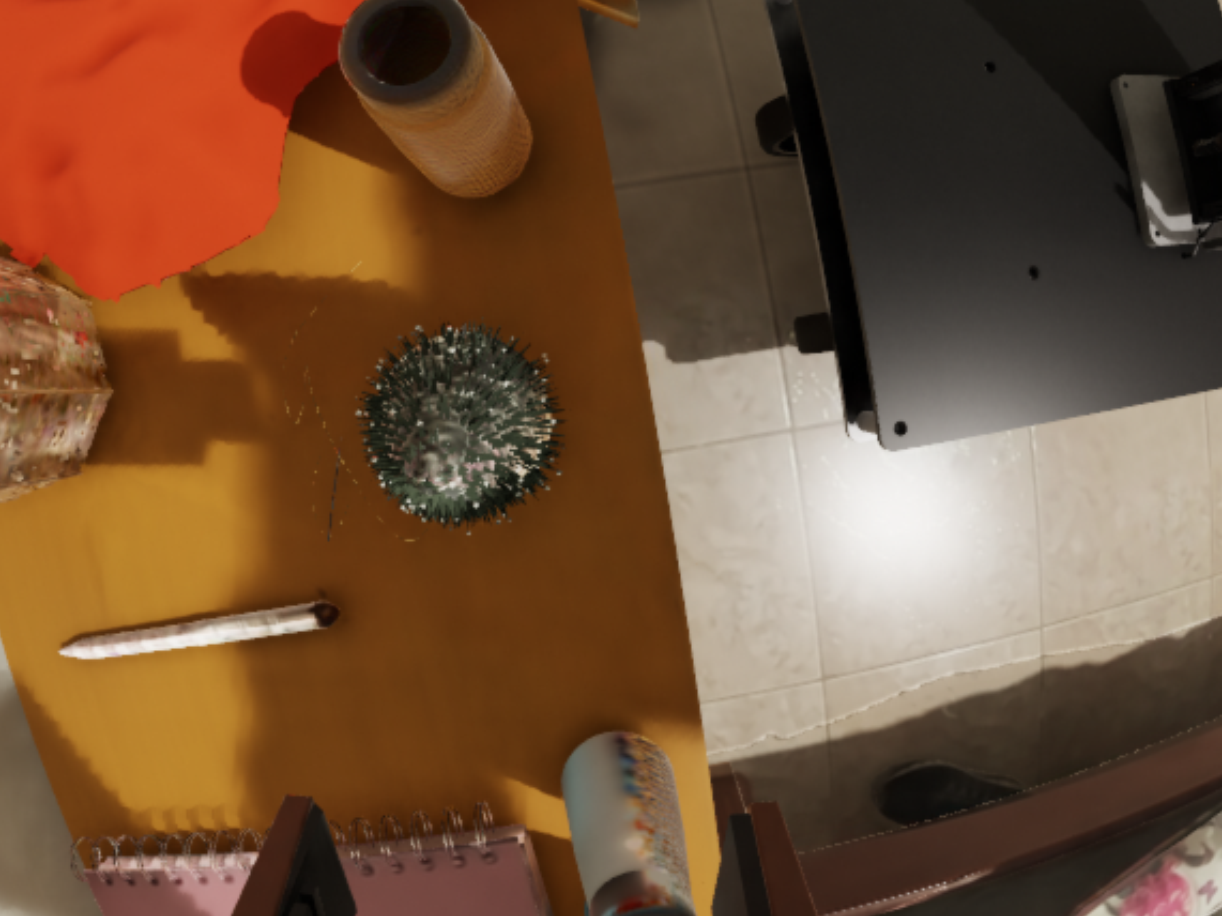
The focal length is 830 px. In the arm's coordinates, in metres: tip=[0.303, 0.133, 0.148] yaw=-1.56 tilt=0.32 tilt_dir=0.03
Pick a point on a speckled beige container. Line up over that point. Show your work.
Speckled beige container: at (35, 401)
Going straight down, the gripper lands at: (559, 572)
Gap right in the image ≈ -0.172 m
Gap up in the image ≈ 0.068 m
Image right, in the arm's axes = (cos(yaw), sin(yaw)) = (cos(-1.56), sin(-1.56)) = (0.011, -1.000)
Image up, in the arm's axes = (-sin(yaw), cos(yaw)) = (1.000, 0.011)
Move = gap right × image right + gap up × image up = -0.172 × (0.011, -1.000) + 0.068 × (1.000, 0.011) = (0.066, 0.173) m
Goal = tip + move = (0.303, 0.133) + (0.066, 0.173) = (0.369, 0.306) m
Length of the move = √(0.066² + 0.173²) = 0.185 m
Already lined up (within 0.02 m)? 0.185 ≥ 0.02, so no
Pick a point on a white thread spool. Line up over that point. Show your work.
White thread spool: at (651, 899)
Going straight down, the gripper lands at: (559, 572)
Gap right in the image ≈ 0.026 m
Gap up in the image ≈ -0.063 m
Image right, in the arm's axes = (cos(yaw), sin(yaw)) = (cos(-1.56), sin(-1.56)) = (0.011, -1.000)
Image up, in the arm's axes = (-sin(yaw), cos(yaw)) = (1.000, 0.011)
Move = gap right × image right + gap up × image up = 0.026 × (0.011, -1.000) + (-0.063) × (1.000, 0.011) = (-0.063, -0.027) m
Goal = tip + move = (0.303, 0.133) + (-0.063, -0.027) = (0.240, 0.106) m
Length of the move = √((-0.063)² + (-0.027)²) = 0.069 m
Already lined up (within 0.02 m)? 0.069 ≥ 0.02, so no
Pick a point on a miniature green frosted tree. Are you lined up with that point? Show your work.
Miniature green frosted tree: at (448, 465)
Going straight down, the gripper lands at: (559, 572)
Gap right in the image ≈ -0.015 m
Gap up in the image ≈ 0.057 m
Image right, in the arm's axes = (cos(yaw), sin(yaw)) = (cos(-1.56), sin(-1.56)) = (0.011, -1.000)
Image up, in the arm's axes = (-sin(yaw), cos(yaw)) = (1.000, 0.011)
Move = gap right × image right + gap up × image up = -0.015 × (0.011, -1.000) + 0.057 × (1.000, 0.011) = (0.057, 0.016) m
Goal = tip + move = (0.303, 0.133) + (0.057, 0.016) = (0.360, 0.149) m
Length of the move = √(0.057² + 0.016²) = 0.059 m
Lined up (within 0.02 m)? 0.059 ≥ 0.02, so no
